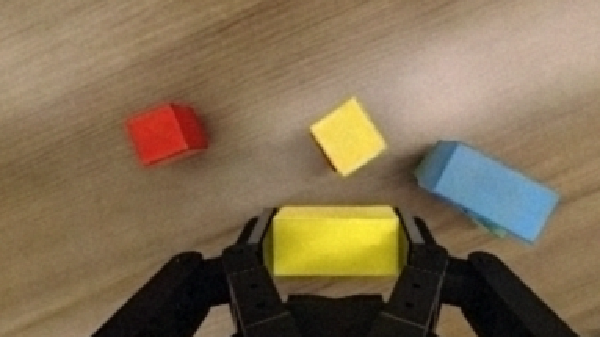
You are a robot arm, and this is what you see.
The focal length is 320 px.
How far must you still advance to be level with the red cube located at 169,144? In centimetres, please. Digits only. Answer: 3.0
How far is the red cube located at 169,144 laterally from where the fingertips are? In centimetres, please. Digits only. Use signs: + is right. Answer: -9.7
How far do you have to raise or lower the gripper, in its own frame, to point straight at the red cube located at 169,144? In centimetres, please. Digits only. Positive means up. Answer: +3.6
